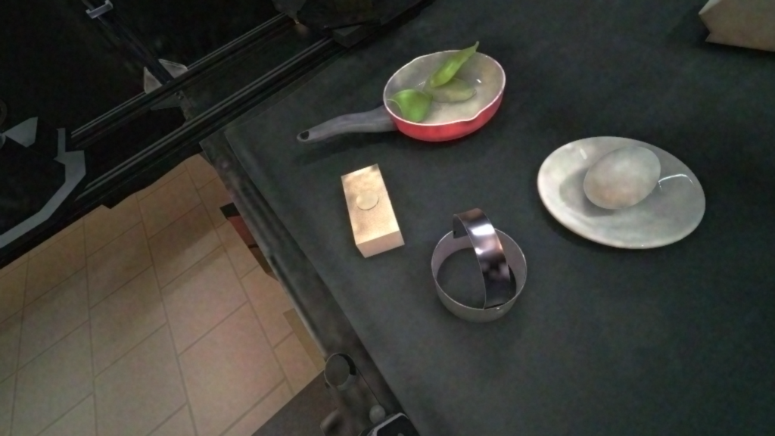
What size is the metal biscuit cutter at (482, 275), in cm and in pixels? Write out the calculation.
Physical size ~ 5.7 cm
Edge pixels: (442, 238), (513, 304)
Size in the image = sqrt((513 - 442)**2 + (304 - 238)**2) = 97 px
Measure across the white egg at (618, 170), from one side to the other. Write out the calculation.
Physical size ~ 3.7 cm
Edge pixels: (609, 152), (635, 203)
Size in the image = sqrt((635 - 609)**2 + (203 - 152)**2) = 57 px
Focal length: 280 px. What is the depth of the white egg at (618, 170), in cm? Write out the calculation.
Distance from the camera = focal length * physical size / size in the image = 280 * 3.7 / 57 = 18.2 cm
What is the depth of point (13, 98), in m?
0.41
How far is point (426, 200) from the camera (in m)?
0.24
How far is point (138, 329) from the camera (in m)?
1.14
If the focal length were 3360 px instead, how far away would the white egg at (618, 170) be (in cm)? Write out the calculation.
Distance from the camera = focal length * physical size / size in the image = 3360 * 3.7 / 57 = 218.1 cm
